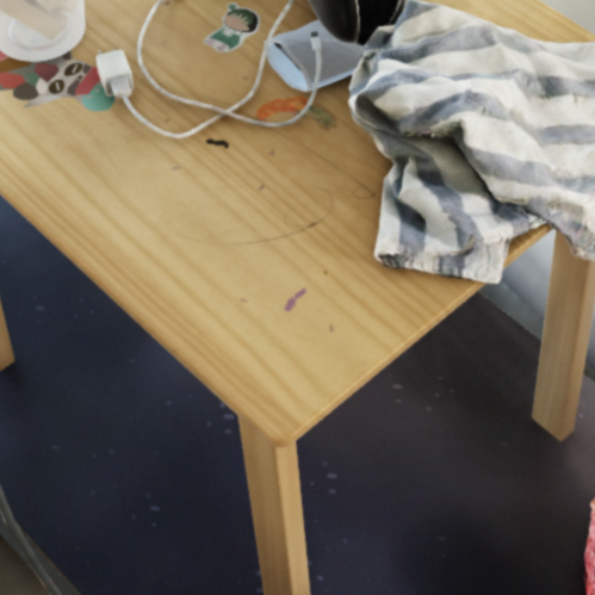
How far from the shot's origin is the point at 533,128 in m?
1.21

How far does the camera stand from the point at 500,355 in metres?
1.76

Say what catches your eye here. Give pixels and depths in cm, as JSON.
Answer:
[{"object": "white charging cable", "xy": [119, 87], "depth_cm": 125.9}, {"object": "grey striped cloth", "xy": [456, 180], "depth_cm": 118.5}]

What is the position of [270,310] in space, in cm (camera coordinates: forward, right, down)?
(113.8, -2.1, 1.0)

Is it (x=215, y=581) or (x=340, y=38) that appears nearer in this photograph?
(x=340, y=38)

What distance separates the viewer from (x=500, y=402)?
5.648ft

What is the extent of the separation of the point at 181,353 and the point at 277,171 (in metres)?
0.20

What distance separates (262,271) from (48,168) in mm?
215

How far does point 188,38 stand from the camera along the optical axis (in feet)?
4.34

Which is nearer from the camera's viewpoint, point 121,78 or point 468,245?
point 468,245

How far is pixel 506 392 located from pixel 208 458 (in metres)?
0.36

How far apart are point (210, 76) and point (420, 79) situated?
21.3 cm

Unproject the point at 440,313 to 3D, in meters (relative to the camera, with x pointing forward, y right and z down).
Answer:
(1.136, 0.112, 0.012)

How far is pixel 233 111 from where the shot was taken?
1267 mm

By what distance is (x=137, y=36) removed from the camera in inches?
52.16

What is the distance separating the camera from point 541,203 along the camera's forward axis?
1173 millimetres

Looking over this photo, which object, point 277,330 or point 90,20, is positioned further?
point 90,20

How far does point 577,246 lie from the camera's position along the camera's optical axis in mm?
1201
